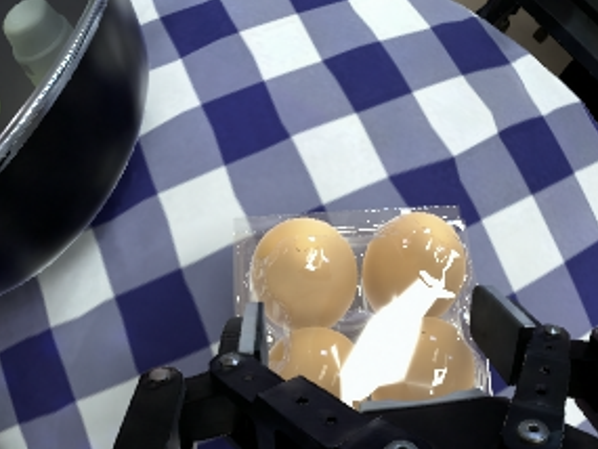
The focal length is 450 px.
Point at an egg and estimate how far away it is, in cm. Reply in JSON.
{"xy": [307, 227], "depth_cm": 16.7}
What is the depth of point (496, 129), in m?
0.241
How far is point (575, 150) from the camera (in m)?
0.236
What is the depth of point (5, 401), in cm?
21.6
